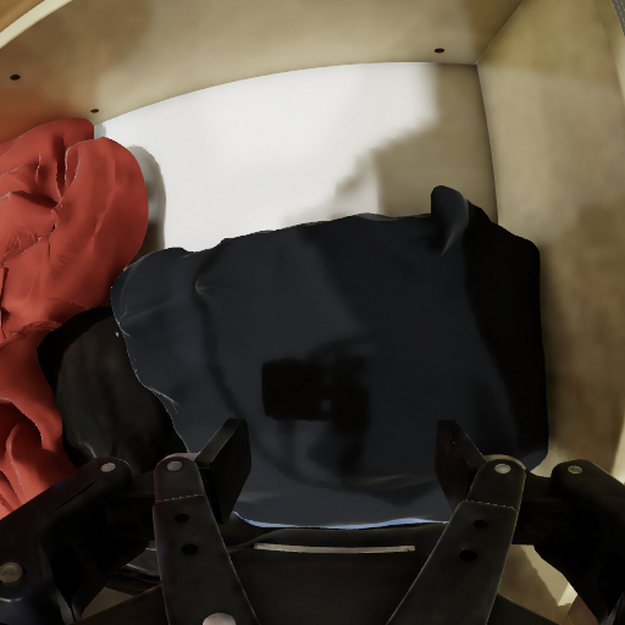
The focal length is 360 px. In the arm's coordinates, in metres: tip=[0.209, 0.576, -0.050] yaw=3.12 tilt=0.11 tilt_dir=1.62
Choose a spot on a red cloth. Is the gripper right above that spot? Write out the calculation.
Red cloth: at (0, 403)
Spot straight below the gripper: (343, 395)
Offset right in the picture ≈ -0.223 m
Offset up in the picture ≈ -0.013 m
Picture right, in the arm's axes = (cos(yaw), sin(yaw)) = (cos(3.12), sin(3.12)) = (-1.000, 0.022)
Picture up, in the arm's axes = (-sin(yaw), cos(yaw)) = (-0.022, -1.000)
Move = offset right × picture right + offset up × picture up = -0.223 × (-1.000, 0.022) + (-0.013) × (-0.022, -1.000) = (0.223, 0.008) m
Target = tip + move = (0.209, 0.576) + (0.223, 0.008) = (0.432, 0.584) m
Length of the move = √(0.223² + 0.008²) = 0.223 m
Lined up (within 0.02 m)? 0.223 ≥ 0.02, so no
